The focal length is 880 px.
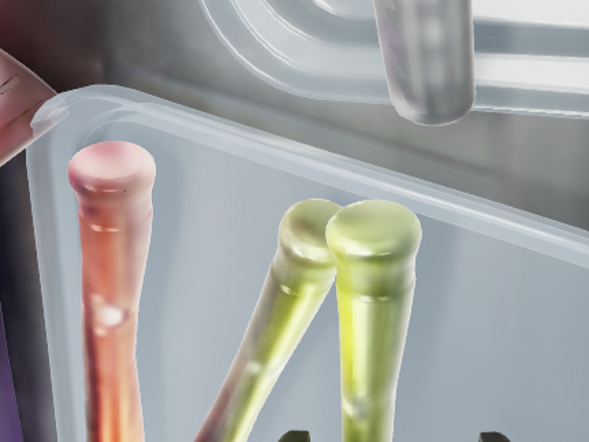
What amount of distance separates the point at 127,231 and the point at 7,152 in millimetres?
18

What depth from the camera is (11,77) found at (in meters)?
0.120

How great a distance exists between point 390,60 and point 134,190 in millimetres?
46

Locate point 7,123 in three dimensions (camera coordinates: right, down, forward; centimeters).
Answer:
(-3.6, -1.2, 11.4)

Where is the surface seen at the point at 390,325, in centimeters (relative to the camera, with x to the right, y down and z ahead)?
(1.1, 1.2, 10.0)

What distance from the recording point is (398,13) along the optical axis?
0.258 ft

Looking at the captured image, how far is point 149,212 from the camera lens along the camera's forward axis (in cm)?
12.2

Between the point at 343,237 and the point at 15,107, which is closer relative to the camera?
the point at 343,237

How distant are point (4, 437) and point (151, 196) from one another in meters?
0.075

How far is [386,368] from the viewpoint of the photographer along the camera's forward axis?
10.6cm

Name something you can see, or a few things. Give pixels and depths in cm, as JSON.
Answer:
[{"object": "red-orange screwdriver", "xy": [111, 262], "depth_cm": 12.2}, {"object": "long grey strip", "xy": [420, 22], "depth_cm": 7.8}, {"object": "yellow-green screwdriver", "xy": [381, 289], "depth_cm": 9.7}]

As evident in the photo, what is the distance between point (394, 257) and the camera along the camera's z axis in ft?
0.307

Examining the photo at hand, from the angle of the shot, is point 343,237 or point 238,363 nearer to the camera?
point 343,237

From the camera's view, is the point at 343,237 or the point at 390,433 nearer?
the point at 343,237

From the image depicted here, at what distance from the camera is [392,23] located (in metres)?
0.080

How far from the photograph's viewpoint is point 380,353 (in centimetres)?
10.3

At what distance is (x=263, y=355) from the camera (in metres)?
0.118
